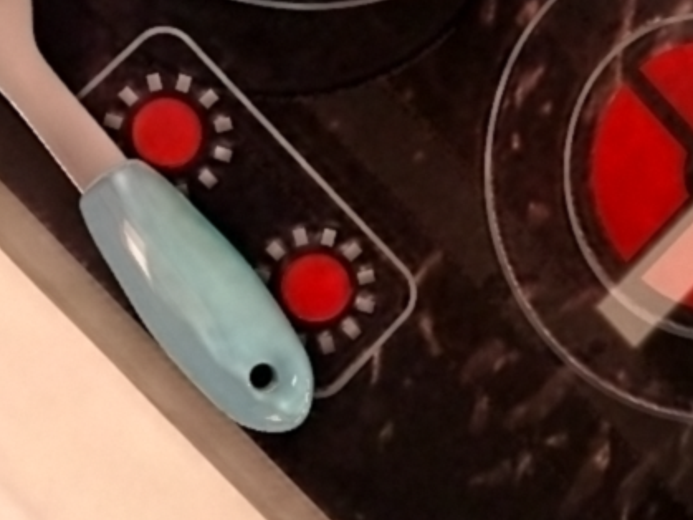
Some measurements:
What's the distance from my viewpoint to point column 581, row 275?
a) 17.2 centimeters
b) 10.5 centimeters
a
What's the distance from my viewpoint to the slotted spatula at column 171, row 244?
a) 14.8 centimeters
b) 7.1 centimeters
a
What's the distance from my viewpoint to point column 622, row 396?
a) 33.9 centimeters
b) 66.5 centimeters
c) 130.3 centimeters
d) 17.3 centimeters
d
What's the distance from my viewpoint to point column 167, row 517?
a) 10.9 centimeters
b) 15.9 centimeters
b
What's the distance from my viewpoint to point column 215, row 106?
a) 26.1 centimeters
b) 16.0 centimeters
b
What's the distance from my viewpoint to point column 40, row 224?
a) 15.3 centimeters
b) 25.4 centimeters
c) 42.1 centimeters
a
